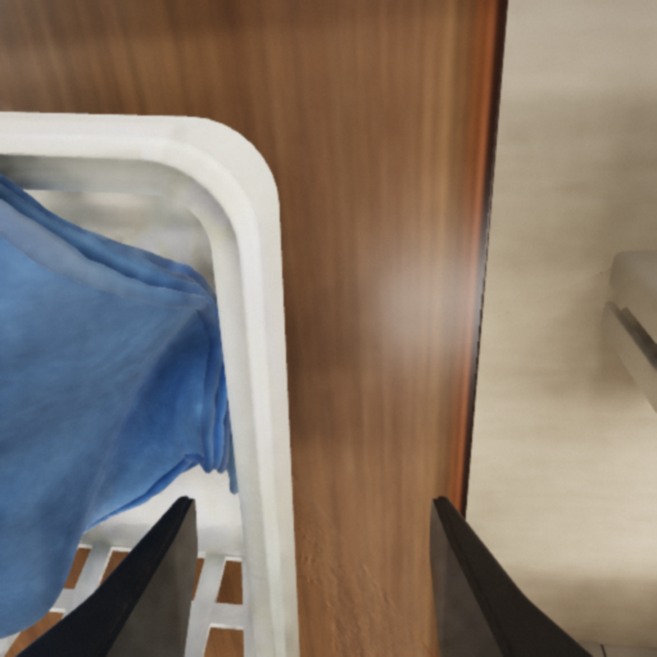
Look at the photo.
Q1. So if I just push forward from here, do I pass within 2 centimeters of pixel (164, 416)? True or false?
A1. false

Q2. How far vertically does pixel (244, 23) sit from the gripper's forward line, in the gripper's own frame?
A2. up: 9 centimeters

Q3. I want to know the distance between the gripper fingertips and pixel (530, 362).
A3. 20 centimeters

Q4. How far left or right of the fingertips is pixel (244, 23)?
A4. left: 1 centimeter

